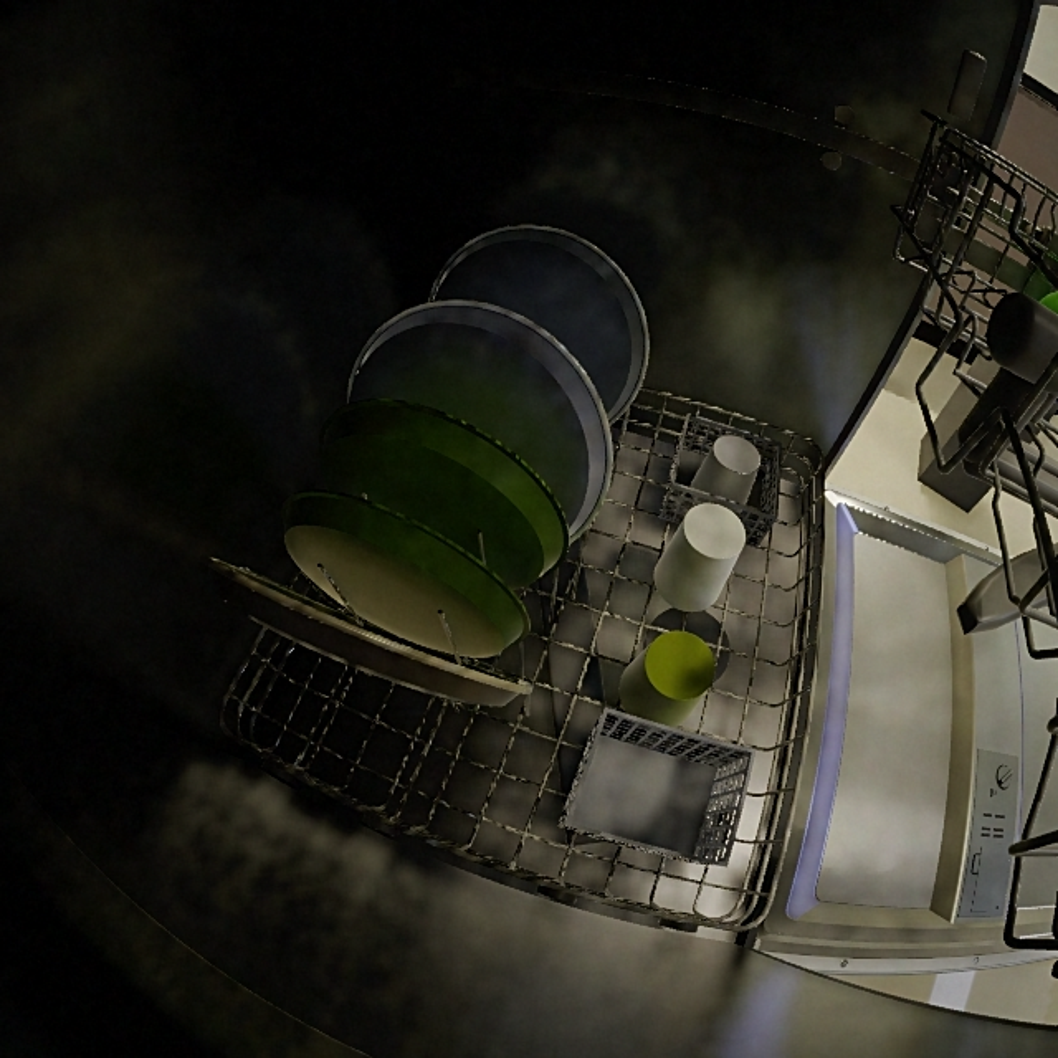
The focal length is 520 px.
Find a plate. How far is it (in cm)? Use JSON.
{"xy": [374, 569], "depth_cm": 29.4}
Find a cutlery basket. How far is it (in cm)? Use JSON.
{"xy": [619, 774], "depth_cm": 40.3}
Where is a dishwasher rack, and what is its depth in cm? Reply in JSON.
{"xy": [552, 886], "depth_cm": 30.0}
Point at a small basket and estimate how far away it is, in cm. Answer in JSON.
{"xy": [680, 476], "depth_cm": 58.0}
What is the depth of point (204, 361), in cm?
27.4
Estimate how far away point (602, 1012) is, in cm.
11.1
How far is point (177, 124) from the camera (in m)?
0.175
